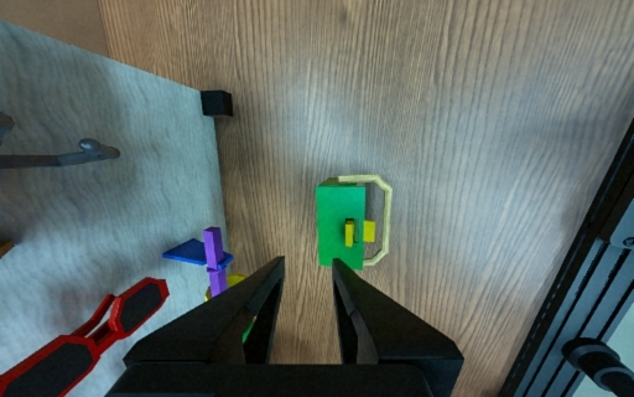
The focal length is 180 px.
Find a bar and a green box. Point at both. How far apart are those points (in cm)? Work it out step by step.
Bar: at (213, 245), depth ≈ 22.6 cm
Green box: at (349, 204), depth ≈ 21.7 cm
Offset in the image plane ≈ 17.3 cm
Depth offset = 22.6 − 21.7 = 0.9 cm
Distance = √(offset in the image plane² + depth offset²) = √(17.3² + 0.9²) = 17.3 cm
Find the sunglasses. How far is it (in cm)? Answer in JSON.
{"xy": [57, 380], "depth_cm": 12.6}
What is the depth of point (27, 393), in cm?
11.4
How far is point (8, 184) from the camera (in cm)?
13.7
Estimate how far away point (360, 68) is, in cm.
24.5
